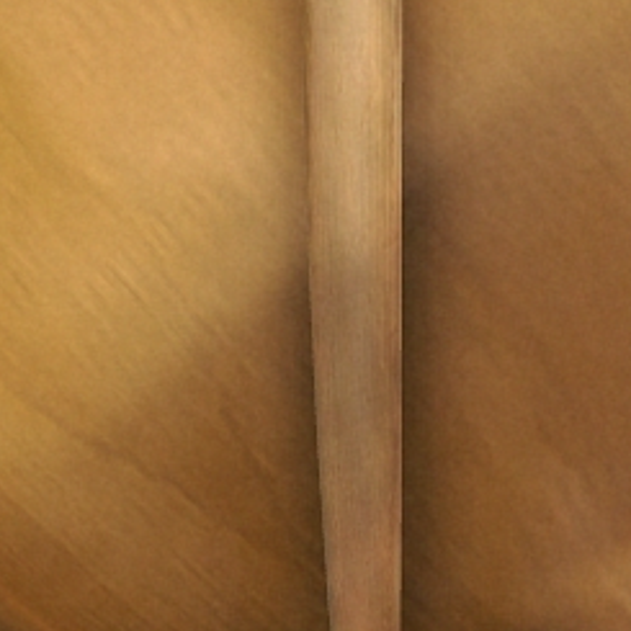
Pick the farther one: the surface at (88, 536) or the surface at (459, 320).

surface at (88, 536)

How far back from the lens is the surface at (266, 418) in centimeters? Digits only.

10.3

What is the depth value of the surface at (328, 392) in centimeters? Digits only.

8.5

